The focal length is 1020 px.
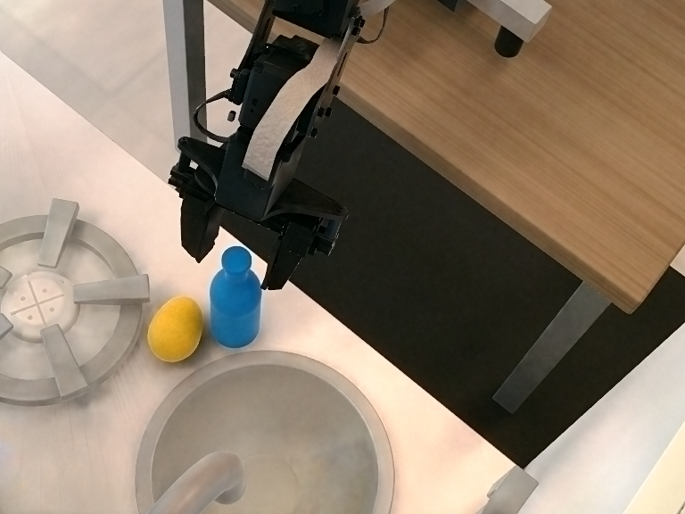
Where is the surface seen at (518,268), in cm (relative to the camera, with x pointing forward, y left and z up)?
(126.6, -21.9, -1.4)

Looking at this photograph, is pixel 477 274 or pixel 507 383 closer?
pixel 507 383

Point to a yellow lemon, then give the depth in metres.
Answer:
(169, 344), 0.633 metres

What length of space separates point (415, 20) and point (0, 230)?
30.9 centimetres

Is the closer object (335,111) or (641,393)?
(641,393)

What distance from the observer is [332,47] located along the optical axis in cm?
48.8

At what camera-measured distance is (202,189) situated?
55.5 cm

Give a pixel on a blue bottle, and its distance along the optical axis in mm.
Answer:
[239,325], 631 mm

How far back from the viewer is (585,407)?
1.20m

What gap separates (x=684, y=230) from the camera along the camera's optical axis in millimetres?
639

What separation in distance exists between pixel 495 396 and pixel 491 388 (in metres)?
0.02

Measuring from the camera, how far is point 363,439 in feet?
2.17

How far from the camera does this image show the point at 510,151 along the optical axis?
65.0 cm

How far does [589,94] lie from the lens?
676 millimetres

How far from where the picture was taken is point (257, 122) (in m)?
0.49

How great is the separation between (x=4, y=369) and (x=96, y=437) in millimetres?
74

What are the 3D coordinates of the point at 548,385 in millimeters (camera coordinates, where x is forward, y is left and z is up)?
(1204, -244, -152)

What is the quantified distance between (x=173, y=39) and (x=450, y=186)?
41.6 cm

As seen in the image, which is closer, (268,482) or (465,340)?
(268,482)

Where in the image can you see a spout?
(210, 474)
